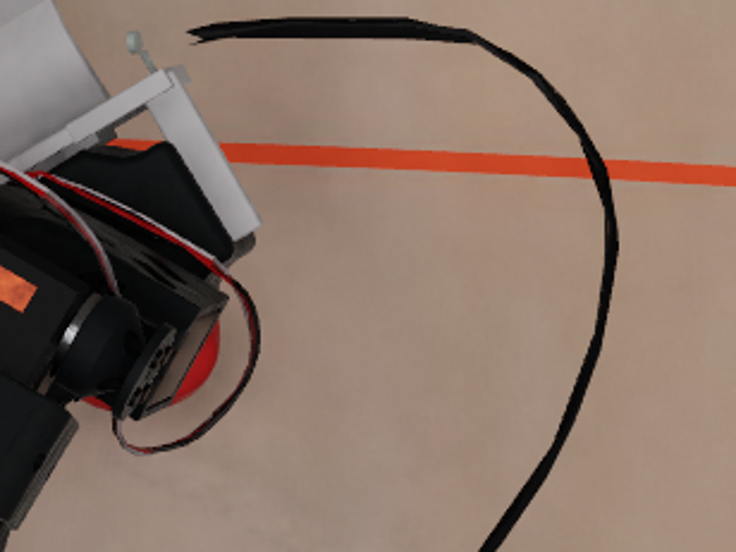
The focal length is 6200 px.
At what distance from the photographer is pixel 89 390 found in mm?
1370

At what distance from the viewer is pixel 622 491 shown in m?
1.586

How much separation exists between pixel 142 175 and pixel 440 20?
19.4 centimetres

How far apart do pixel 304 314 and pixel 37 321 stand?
0.777 feet

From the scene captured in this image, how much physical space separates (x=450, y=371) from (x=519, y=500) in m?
0.158

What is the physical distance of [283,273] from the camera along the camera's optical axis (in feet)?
5.240

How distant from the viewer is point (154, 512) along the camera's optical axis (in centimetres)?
158.1

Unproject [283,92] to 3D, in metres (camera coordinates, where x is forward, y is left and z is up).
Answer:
(1.609, 0.022, 0.048)

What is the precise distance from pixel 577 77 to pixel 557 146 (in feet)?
0.064

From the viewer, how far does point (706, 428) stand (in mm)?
1591

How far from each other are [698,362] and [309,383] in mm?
100

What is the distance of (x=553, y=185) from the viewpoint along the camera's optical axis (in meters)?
1.605

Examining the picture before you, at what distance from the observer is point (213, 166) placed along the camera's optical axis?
144.3 centimetres

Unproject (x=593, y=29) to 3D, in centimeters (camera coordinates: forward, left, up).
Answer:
(161.6, -5.9, 6.4)

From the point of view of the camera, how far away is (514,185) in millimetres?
1605

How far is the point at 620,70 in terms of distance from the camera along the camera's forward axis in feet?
5.293

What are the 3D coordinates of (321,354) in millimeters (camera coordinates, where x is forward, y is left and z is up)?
(1592, 12, -20)

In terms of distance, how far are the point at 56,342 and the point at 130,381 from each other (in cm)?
2.2
